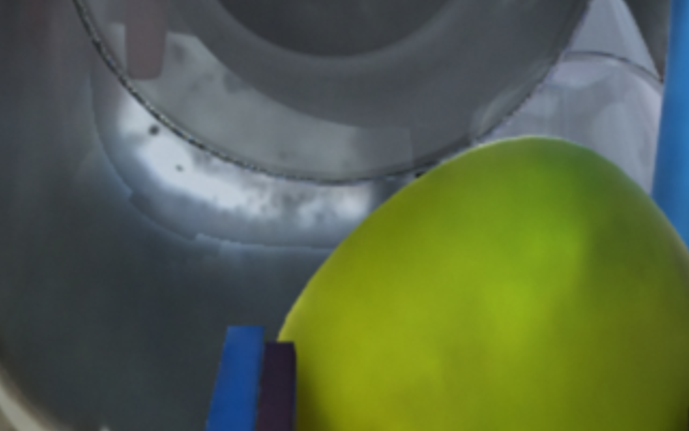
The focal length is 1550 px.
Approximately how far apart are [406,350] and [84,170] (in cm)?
59.2

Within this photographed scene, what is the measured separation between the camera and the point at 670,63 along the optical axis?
20.1 cm

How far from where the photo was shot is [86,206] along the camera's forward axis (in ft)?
2.300

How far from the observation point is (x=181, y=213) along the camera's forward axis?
73.9 centimetres

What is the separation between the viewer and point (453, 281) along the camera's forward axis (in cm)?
12.6

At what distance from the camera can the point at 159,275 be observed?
2.355 ft

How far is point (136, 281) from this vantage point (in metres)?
0.706

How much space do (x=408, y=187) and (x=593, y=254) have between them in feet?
0.067

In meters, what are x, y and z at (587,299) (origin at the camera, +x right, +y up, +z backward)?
(0.020, -0.007, -0.125)

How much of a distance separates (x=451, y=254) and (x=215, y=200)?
0.619m

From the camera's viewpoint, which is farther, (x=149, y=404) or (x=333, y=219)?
(x=333, y=219)

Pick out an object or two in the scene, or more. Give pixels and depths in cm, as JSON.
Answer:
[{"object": "yellow-green fruit", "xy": [524, 264], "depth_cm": 12.4}]

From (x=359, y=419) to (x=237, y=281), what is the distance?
604 mm

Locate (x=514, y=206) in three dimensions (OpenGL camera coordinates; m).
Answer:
(0.014, 0.001, -0.128)

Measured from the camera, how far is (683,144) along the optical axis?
0.197m

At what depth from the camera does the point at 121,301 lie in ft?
2.267
